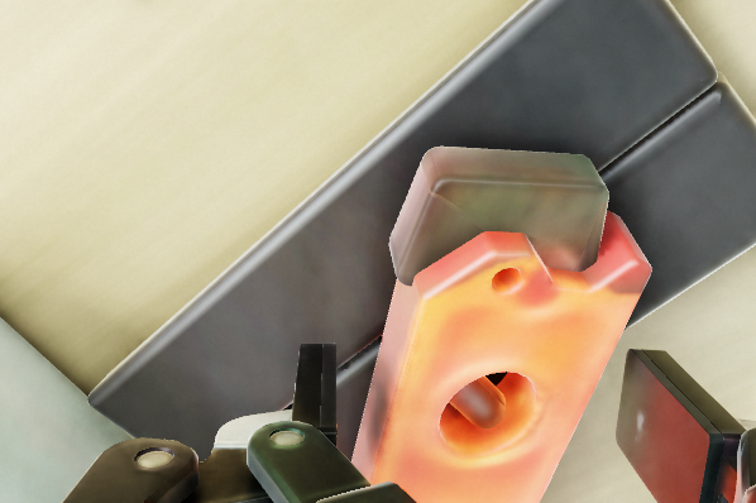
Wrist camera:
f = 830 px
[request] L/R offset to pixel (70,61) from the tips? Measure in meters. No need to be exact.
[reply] 0.08 meters to the left
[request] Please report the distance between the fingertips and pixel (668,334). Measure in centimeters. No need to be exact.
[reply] 5 centimeters
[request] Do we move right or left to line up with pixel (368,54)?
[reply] left
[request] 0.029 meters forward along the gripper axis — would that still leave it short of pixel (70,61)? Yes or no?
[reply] no
